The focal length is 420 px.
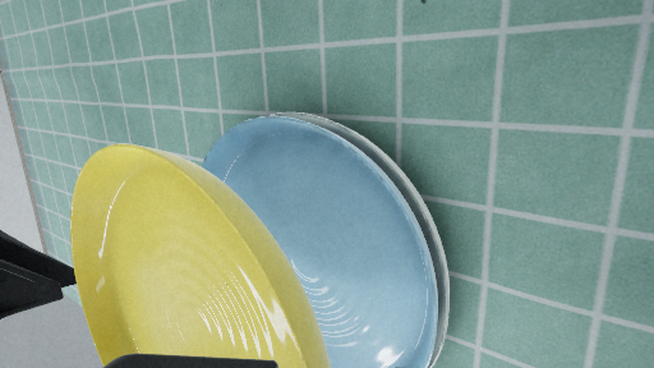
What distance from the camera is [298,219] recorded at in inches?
9.92

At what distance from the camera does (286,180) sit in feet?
0.820

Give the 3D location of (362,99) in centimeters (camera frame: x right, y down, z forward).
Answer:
(1.9, -4.5, 22.2)

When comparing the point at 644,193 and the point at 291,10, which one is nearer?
the point at 644,193

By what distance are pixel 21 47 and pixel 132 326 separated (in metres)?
0.442

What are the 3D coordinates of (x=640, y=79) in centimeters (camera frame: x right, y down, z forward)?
(11.2, -3.7, 14.8)

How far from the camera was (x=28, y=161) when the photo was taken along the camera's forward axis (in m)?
0.595

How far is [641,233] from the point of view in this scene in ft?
0.522

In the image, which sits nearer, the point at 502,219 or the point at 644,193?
the point at 644,193

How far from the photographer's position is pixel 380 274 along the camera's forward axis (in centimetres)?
22.5

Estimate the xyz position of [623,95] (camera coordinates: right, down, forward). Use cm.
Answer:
(10.9, -3.2, 15.2)

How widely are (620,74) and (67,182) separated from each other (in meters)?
0.570

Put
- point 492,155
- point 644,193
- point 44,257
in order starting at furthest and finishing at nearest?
point 44,257, point 492,155, point 644,193

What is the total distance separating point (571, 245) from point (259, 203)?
17.5 centimetres

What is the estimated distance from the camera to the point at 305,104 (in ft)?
0.811

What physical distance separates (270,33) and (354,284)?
15.7 centimetres

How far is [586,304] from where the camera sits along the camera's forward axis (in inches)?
6.99

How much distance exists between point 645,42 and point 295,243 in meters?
0.194

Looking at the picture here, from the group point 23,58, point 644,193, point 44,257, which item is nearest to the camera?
point 644,193

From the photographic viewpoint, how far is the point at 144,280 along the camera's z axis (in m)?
0.220

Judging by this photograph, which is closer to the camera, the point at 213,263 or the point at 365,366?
the point at 213,263

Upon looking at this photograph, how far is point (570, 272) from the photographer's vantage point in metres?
0.179

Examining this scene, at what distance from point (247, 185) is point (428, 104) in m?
0.132
